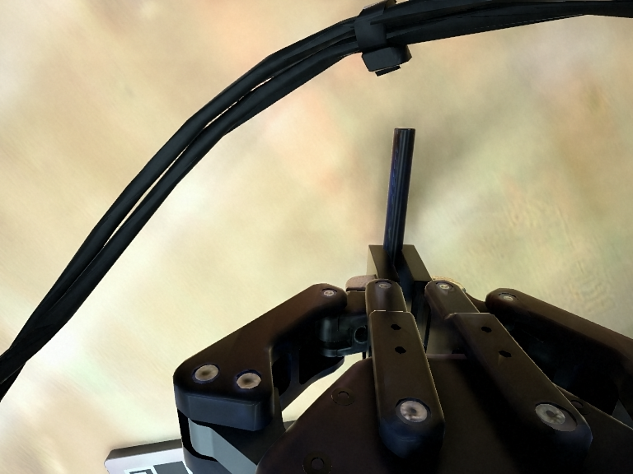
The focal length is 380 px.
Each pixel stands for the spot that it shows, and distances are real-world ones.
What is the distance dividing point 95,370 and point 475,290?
222 mm

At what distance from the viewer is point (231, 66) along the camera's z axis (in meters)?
0.160

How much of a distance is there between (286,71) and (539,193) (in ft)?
0.475

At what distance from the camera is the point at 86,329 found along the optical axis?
0.211m

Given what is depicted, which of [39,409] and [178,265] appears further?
[39,409]

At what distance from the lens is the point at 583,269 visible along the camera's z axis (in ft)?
0.636

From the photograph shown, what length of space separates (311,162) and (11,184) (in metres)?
0.145

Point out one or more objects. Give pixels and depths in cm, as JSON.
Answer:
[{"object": "black pen", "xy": [391, 233], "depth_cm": 15.7}]

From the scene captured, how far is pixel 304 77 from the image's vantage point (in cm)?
9.4

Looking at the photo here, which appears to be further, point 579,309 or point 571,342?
point 579,309

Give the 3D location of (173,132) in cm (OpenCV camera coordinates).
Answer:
(-6.5, -4.8, 17.0)

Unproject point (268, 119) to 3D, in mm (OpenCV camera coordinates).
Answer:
(-22, -53, 168)

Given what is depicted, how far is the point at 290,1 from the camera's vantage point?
15.1 cm

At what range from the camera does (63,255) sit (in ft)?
0.636

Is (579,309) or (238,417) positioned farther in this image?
(579,309)

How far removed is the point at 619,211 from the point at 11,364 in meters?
0.242

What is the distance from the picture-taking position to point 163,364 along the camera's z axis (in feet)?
0.720

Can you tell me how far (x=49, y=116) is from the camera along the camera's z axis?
16.8 cm
